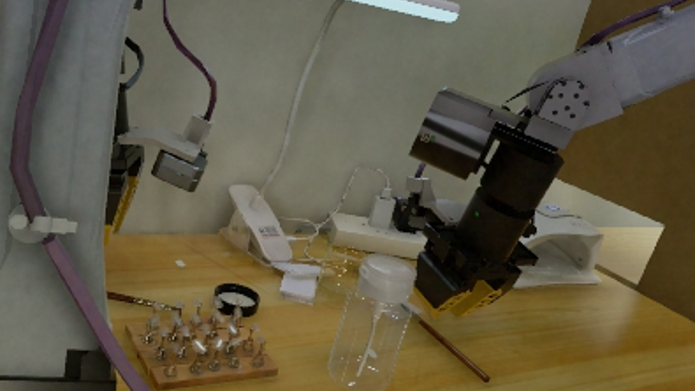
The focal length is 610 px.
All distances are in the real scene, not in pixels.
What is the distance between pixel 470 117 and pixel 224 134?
13.37 inches

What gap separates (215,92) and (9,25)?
0.999 feet

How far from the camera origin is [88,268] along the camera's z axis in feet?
0.742

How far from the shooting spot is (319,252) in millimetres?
831

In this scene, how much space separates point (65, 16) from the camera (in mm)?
227

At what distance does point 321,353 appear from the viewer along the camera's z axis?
1.935ft

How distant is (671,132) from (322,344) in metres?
0.672

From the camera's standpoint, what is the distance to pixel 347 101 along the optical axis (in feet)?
2.849

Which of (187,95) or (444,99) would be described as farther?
(187,95)

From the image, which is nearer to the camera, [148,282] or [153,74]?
[148,282]

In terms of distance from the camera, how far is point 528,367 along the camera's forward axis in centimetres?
67.5

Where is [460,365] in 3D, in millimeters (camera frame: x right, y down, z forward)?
(113, 174, 639)

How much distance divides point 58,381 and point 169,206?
57.5cm

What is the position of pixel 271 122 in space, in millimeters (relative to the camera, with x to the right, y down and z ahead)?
(-102, -97, 812)

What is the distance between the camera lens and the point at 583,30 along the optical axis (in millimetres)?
1075

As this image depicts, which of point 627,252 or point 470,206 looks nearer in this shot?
point 470,206

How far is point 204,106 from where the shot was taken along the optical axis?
0.750 m
